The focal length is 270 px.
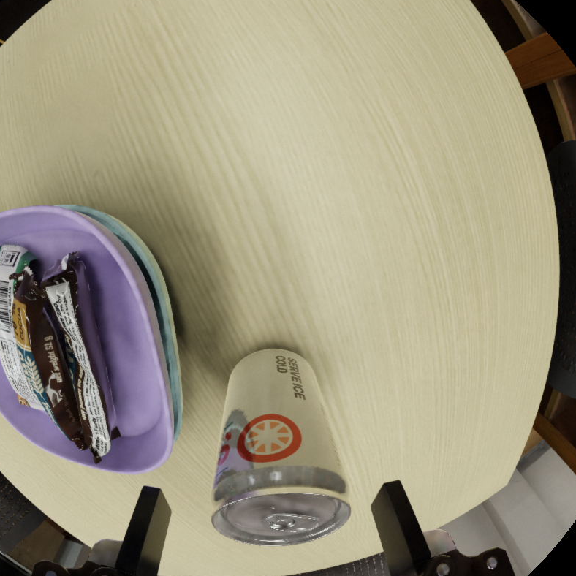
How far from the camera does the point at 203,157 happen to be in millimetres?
135

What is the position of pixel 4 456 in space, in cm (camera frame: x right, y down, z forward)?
(-44.3, 27.3, 18.7)

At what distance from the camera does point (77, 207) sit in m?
0.10

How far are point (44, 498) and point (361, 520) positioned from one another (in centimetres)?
52.0

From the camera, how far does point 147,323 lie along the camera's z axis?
0.10 meters

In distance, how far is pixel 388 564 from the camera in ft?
0.18

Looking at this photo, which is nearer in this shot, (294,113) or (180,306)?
(294,113)

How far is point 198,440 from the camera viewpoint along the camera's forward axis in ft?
0.61

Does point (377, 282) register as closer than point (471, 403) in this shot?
Yes

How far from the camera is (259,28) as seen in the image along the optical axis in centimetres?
11.4

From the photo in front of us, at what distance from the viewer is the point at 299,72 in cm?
12.6

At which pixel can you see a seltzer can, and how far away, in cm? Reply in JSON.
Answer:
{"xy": [273, 476], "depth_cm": 7.3}

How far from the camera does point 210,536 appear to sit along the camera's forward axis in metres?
0.24

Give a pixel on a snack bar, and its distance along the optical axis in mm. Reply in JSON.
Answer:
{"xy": [77, 333], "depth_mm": 100}

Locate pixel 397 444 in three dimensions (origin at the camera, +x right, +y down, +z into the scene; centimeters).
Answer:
(10.7, 14.5, 21.0)

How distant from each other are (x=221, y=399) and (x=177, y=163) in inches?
6.26

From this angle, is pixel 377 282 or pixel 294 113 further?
pixel 377 282

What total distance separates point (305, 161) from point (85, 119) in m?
0.15

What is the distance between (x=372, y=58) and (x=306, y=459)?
0.22 m
